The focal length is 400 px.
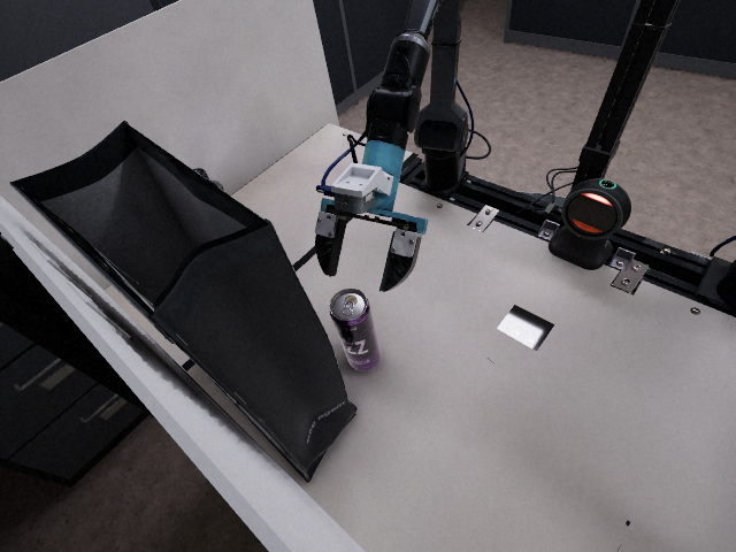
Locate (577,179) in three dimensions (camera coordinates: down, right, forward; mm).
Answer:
(-172, 375, 720)

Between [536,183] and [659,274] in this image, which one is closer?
[659,274]

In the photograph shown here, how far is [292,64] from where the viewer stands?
0.973m

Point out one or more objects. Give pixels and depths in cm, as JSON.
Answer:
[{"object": "dark grey bag", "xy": [123, 205], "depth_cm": 46.7}, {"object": "round black barcode scanner", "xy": [607, 199], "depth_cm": 62.6}, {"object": "purple can", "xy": [354, 308], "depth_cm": 55.0}]

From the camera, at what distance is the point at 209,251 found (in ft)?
0.991

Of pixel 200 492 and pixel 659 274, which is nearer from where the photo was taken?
pixel 659 274

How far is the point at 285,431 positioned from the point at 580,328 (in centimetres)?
48.5

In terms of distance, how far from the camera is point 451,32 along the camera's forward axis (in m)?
0.686

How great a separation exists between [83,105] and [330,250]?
506mm

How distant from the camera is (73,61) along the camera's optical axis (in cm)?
65.3

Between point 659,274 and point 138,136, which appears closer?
point 138,136

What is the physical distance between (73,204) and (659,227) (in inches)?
81.51

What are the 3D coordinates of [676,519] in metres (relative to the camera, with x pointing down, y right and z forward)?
(0.291, 0.370, 0.482)

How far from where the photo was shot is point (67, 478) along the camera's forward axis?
135.2 cm

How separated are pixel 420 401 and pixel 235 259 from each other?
1.330 feet

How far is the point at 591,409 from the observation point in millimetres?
572

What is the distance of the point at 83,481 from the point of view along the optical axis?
141.7 cm

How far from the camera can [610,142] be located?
647 millimetres
